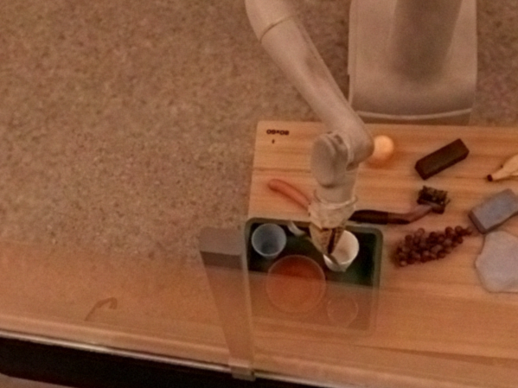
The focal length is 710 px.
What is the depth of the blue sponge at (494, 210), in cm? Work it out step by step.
Physical size ≈ 6.5 cm
Opposite edges: (489, 200), (502, 223)
Size in the image = sqrt((502 - 489)^2 + (223 - 200)^2) = 26 px
Depth = focal length * physical size / size in the image = 710 * 6.5 / 26 = 177.5 cm
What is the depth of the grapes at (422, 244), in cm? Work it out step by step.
Physical size ≈ 16.3 cm
Opposite edges: (397, 249), (462, 238)
Size in the image = sqrt((462 - 397)^2 + (249 - 238)^2) = 66 px
Depth = focal length * physical size / size in the image = 710 * 16.3 / 66 = 175.3 cm
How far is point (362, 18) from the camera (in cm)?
215.4
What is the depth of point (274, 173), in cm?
187.9
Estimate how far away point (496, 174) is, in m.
1.77
